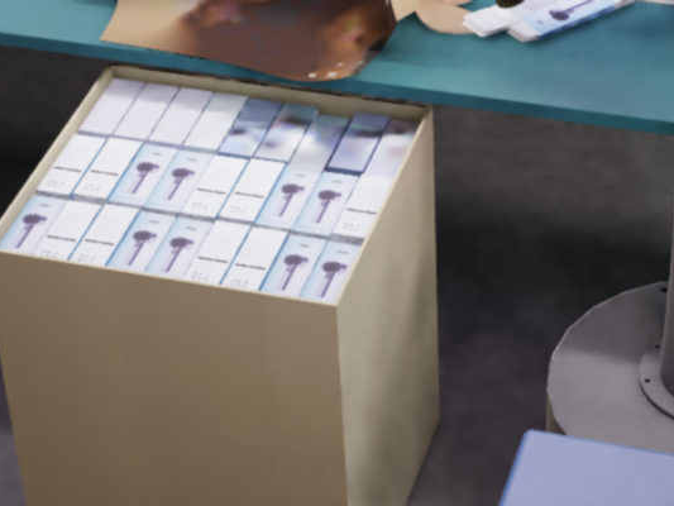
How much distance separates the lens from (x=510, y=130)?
15.657 ft

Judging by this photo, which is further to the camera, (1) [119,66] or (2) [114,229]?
(1) [119,66]

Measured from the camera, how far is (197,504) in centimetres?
359.0

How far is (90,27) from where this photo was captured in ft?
12.336

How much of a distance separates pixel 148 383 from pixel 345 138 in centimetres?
52.0

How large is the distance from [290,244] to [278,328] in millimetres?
158

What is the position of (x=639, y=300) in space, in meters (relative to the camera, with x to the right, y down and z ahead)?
(0.511, 0.080, 3.770)

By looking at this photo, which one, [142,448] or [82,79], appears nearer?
[142,448]

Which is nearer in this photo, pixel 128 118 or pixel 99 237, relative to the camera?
pixel 99 237

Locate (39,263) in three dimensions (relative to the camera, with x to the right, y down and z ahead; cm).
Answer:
(-44.9, 1.6, 336.9)

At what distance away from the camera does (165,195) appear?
351.3 cm

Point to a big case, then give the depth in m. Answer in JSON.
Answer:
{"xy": [305, 371], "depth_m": 3.338}

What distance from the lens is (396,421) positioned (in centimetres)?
372.4

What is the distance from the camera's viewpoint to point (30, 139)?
4.827 m

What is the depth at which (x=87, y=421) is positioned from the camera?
355.0 cm

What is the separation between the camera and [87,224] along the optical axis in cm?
345.7

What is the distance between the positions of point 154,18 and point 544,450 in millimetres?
1020

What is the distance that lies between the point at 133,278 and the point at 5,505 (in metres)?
0.779
